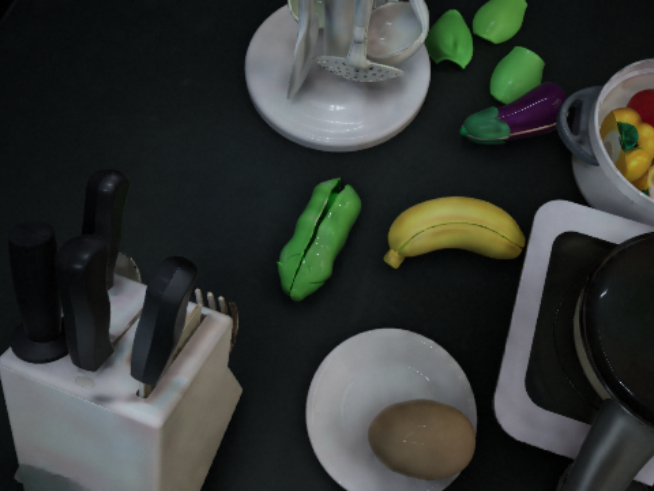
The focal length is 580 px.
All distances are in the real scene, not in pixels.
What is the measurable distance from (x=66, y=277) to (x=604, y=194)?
0.322 metres

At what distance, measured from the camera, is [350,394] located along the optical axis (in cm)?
35.0

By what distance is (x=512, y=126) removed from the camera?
1.300 ft

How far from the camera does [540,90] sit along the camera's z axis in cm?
39.7

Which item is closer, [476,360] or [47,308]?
[47,308]

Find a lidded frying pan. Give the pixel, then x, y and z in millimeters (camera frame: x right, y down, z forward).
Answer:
[623, 442], at (147, 98, 282)

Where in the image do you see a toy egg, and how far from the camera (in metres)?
(401, 441), 0.299 metres

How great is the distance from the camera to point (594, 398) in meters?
0.319

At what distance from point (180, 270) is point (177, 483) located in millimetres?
136

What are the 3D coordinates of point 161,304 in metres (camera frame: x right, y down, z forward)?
(-0.052, 0.019, 0.182)

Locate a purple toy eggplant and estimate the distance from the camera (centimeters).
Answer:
[549,98], 39.2 centimeters

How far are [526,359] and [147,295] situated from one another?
9.04 inches

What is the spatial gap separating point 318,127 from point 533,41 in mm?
193

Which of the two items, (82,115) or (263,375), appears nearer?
(263,375)

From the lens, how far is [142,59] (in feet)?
1.456

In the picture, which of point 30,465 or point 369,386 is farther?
point 369,386

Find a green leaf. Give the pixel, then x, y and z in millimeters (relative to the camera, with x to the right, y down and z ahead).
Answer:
(502, 22), at (136, -173, 444)

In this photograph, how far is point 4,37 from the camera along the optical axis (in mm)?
450

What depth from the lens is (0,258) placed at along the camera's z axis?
384mm

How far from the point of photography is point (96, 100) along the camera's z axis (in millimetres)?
430

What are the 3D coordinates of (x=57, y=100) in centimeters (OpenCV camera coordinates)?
(-19.8, -10.7, 42.9)
